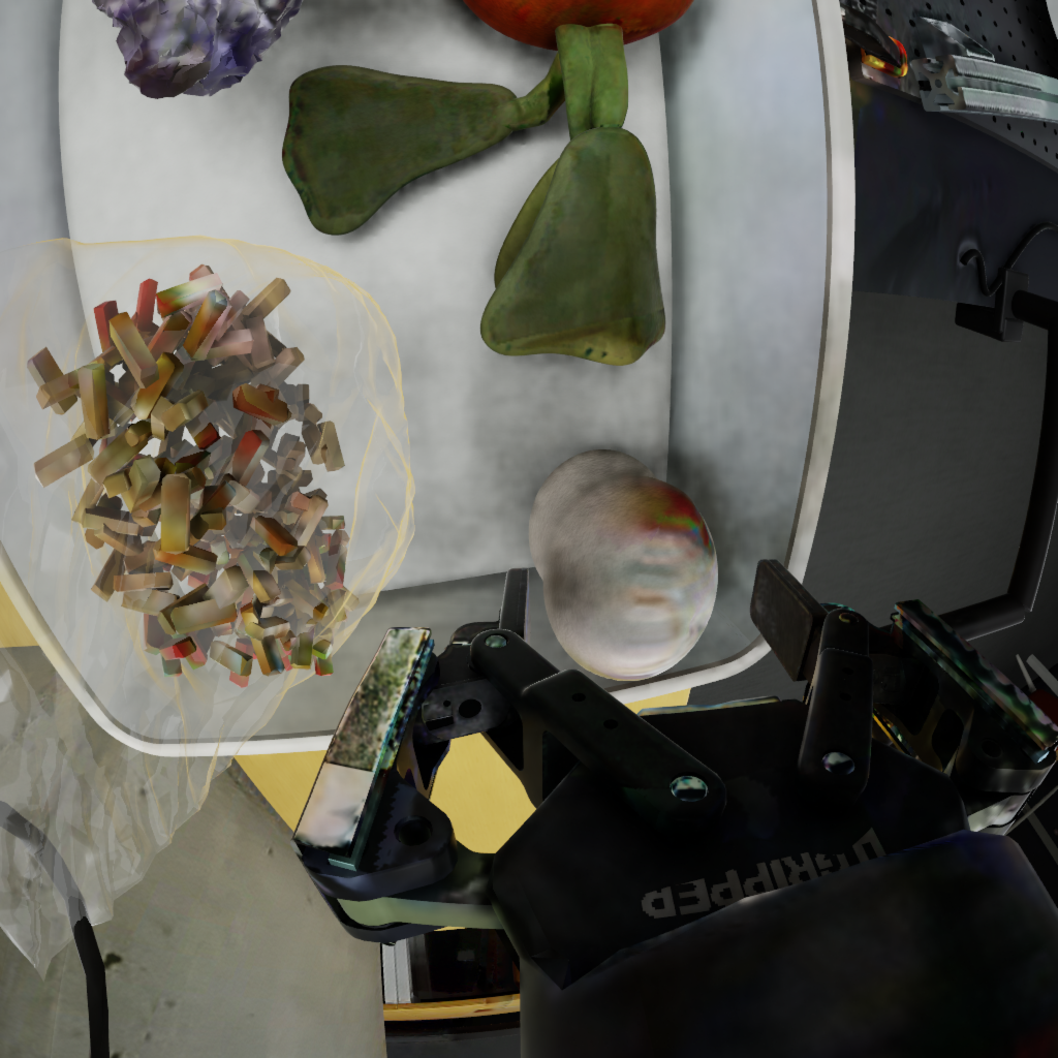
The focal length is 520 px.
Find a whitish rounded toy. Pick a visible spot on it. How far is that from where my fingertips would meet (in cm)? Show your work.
Where the fingertips would meet: pixel (641, 579), depth ≈ 16.7 cm
Whitish rounded toy: pixel (605, 590), depth ≈ 15.5 cm
Forward = object depth - fingertip depth = 15.5 - 16.7 = -1.2 cm
Right of the fingertips ≈ -1.3 cm
Down from the fingertips ≈ 0.2 cm
Distance = √(forward² + right² + down²) = √((-1.2)² + (-1.3)² + 0.2²) = 1.8 cm
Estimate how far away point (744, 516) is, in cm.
19.5
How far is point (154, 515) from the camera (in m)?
0.086
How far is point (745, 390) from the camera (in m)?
0.175
